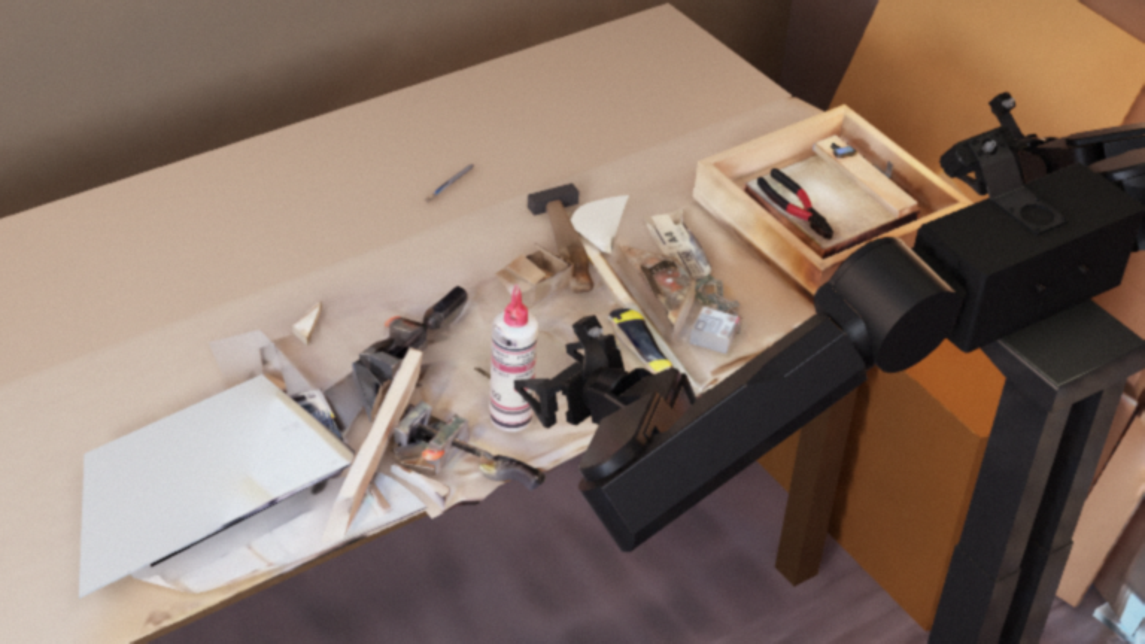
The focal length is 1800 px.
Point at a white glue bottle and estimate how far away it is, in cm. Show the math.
Location: (510, 362)
Edge pixels: (490, 370), (535, 372)
Size in the image = √((535 − 490)² + (372 − 370)²) = 45 px
Real size ≈ 6.0 cm
Depth = focal length × real size / size in the image = 1800 × 6.0 / 45 = 240.0 cm
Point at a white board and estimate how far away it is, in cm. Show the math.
Location: (148, 474)
Edge pixels: (82, 526), (310, 414)
Size in the image = √((310 − 82)² + (526 − 414)²) = 254 px
Real size ≈ 33.6 cm
Depth = focal length × real size / size in the image = 1800 × 33.6 / 254 = 238.1 cm
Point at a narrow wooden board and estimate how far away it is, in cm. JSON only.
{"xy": [358, 482], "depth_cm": 232.2}
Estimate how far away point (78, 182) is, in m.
3.462
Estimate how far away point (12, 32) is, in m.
3.197
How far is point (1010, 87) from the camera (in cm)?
351.0
